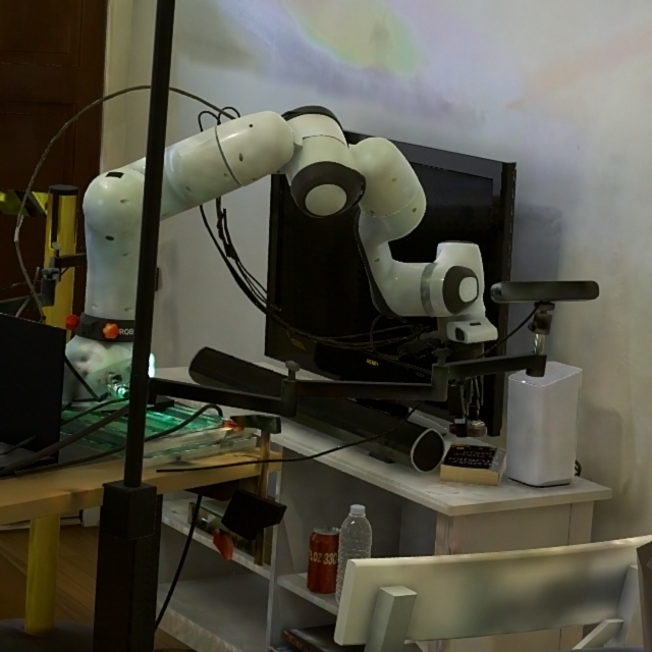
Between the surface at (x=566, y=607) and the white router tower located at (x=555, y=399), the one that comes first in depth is the surface at (x=566, y=607).
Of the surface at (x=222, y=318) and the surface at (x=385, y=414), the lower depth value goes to the surface at (x=385, y=414).
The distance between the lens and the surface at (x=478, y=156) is 4.0 meters.
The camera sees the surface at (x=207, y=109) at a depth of 5.3 meters.
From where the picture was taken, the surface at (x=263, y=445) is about 3.5 meters away.
